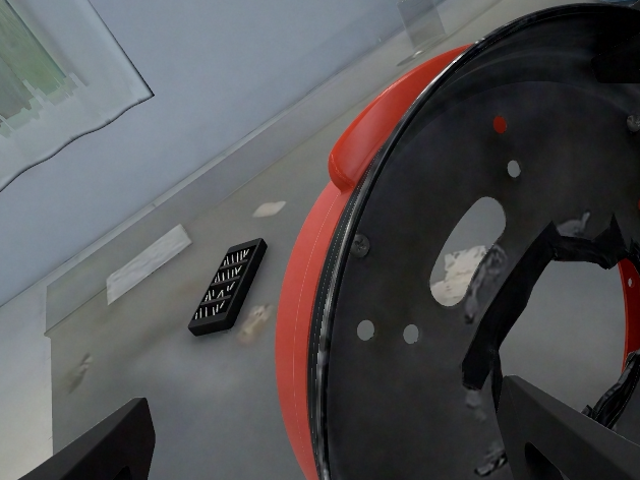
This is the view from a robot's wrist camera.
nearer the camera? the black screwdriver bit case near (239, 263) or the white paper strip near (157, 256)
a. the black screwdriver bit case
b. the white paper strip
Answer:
a
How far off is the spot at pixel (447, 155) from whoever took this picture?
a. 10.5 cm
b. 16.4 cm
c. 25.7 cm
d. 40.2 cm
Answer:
b
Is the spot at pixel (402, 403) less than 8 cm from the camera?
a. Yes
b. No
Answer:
b
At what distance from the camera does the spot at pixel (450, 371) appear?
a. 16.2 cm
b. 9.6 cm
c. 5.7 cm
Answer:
a
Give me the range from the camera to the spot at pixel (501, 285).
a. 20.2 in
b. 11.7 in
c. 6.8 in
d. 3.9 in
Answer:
c
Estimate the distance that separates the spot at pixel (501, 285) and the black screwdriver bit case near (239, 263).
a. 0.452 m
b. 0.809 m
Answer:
a
